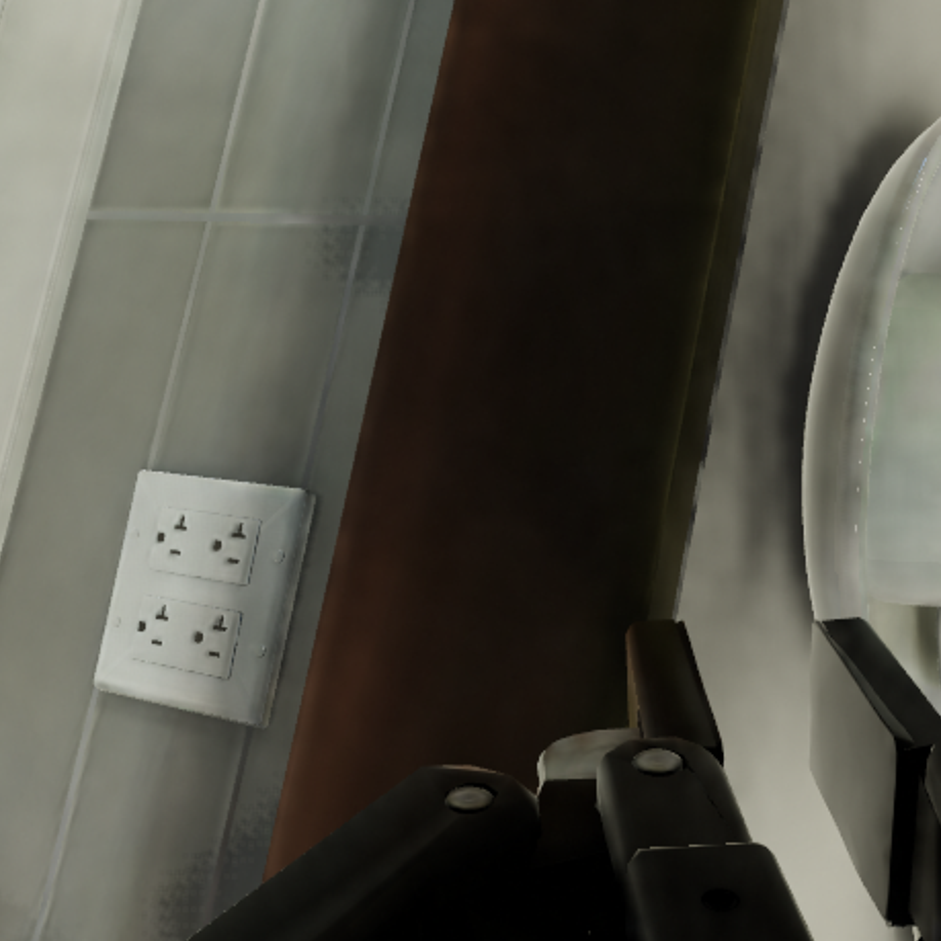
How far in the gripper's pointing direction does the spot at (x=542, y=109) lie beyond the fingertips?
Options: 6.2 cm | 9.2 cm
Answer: 6.2 cm
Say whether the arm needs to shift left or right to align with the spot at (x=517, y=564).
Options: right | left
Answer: left
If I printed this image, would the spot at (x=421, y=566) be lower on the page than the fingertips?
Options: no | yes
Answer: no
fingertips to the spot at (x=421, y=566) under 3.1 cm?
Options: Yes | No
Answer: No
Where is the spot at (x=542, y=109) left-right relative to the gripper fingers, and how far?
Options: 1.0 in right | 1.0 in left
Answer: 1.0 in left
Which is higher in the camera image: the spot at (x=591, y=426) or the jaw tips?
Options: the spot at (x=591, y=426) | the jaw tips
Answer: the spot at (x=591, y=426)
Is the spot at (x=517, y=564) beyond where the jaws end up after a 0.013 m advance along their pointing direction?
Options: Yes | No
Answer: Yes
